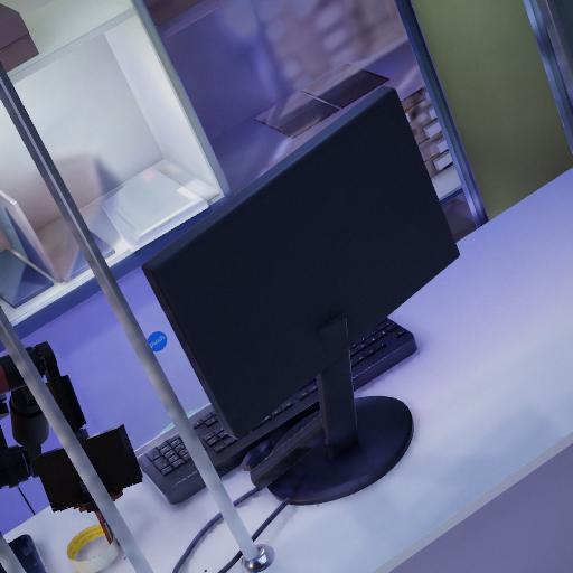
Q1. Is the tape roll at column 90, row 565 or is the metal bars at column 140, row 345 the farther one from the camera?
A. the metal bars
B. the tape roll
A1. B.

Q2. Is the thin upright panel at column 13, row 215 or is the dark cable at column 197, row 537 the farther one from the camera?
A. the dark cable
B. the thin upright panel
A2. B.

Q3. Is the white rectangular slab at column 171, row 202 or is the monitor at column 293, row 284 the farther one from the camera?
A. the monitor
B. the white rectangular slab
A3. B.

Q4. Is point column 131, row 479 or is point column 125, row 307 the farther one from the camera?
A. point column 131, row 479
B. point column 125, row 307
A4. A.

